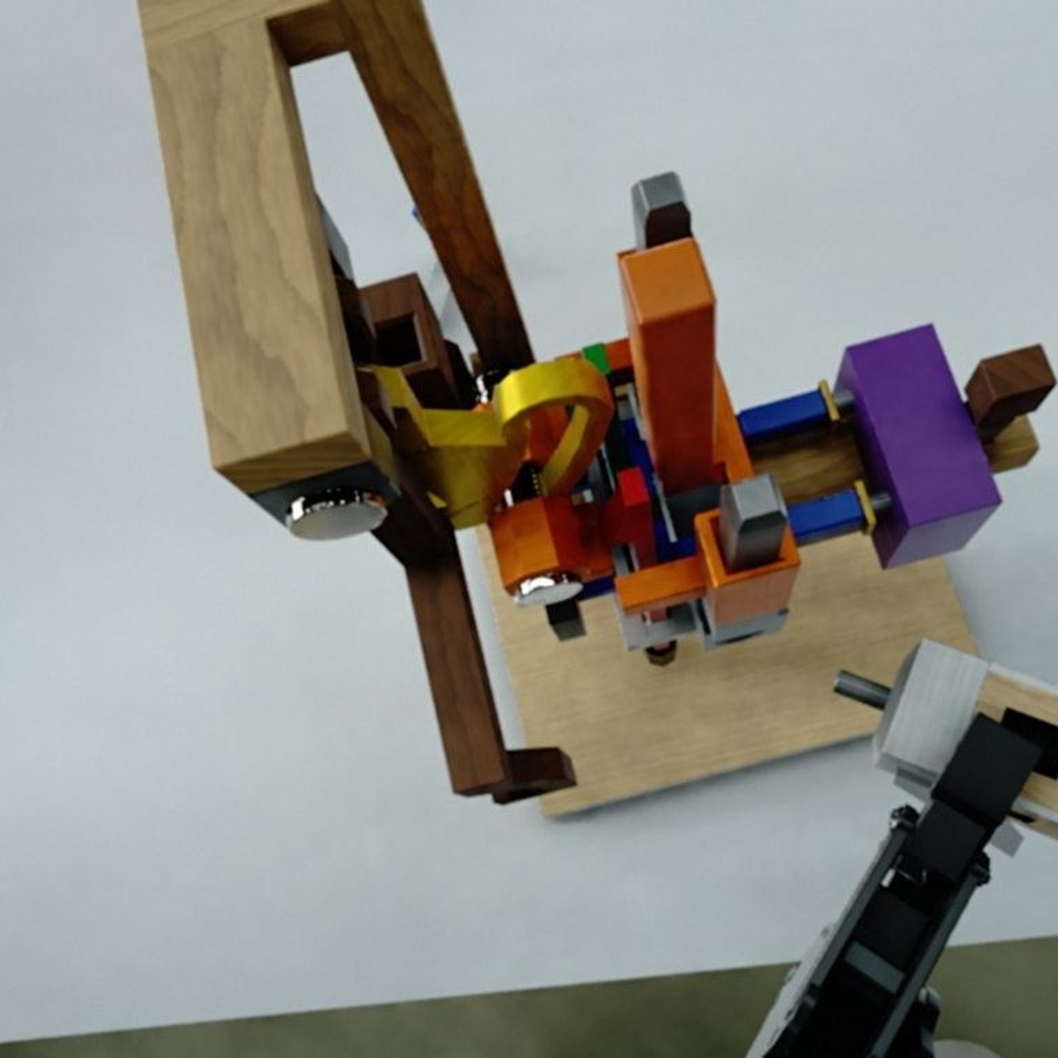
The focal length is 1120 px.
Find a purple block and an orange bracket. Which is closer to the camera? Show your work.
Purple block: at (923, 470), depth ≈ 28.4 cm
Orange bracket: at (666, 285), depth ≈ 18.5 cm
Depths: 18.5 < 28.4
Closer to the camera: orange bracket
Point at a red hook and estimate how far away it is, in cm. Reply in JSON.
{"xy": [628, 525], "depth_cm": 24.4}
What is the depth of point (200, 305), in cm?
16.2
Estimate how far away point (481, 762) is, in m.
0.239
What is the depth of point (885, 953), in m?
0.222
